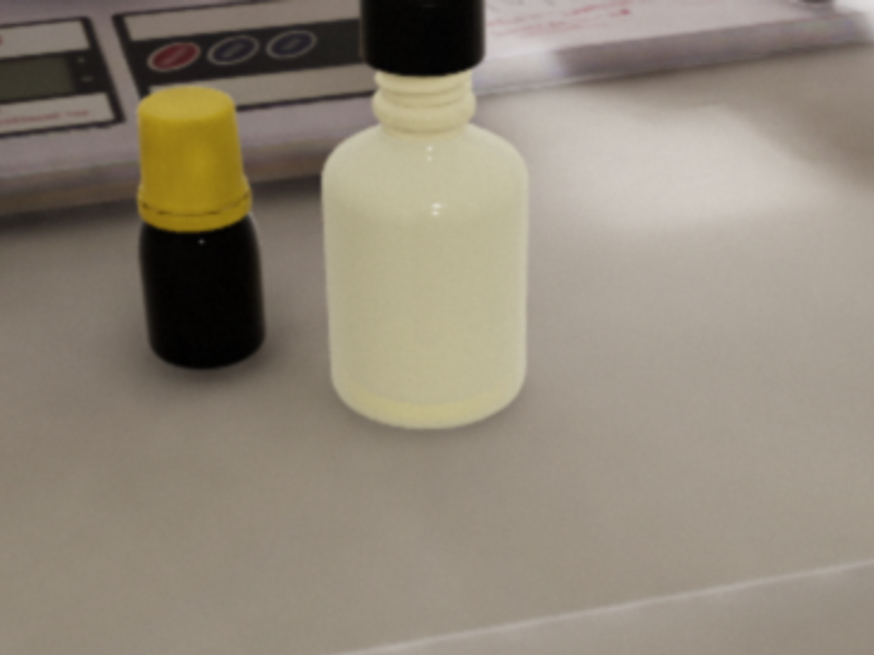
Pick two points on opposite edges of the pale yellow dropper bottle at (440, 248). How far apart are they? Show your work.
Physical size ~ 3.9 cm
Opposite edges: (324, 248), (525, 248)
Apparent size = 525 - 324 = 201 px
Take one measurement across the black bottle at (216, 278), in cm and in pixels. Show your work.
Physical size ~ 2.5 cm
Opposite edges: (140, 285), (261, 275)
Apparent size = sqrt((261 - 140)**2 + (285 - 275)**2) = 121 px
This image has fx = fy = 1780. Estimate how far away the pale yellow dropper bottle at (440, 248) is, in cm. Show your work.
Distance = focal length * physical size / apparent size = 1780 * 3.9 / 201 = 34.5 cm
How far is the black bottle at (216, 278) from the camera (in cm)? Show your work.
Distance = focal length * physical size / apparent size = 1780 * 2.5 / 121 = 36.8 cm
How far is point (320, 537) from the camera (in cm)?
32.4
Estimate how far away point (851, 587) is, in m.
0.322
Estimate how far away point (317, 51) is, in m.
0.470
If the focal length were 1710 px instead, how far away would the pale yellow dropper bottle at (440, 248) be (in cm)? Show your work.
Distance = focal length * physical size / apparent size = 1710 * 3.9 / 201 = 33.2 cm
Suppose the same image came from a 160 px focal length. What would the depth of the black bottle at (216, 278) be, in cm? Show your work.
Distance = focal length * physical size / apparent size = 160 * 2.5 / 121 = 3.3 cm
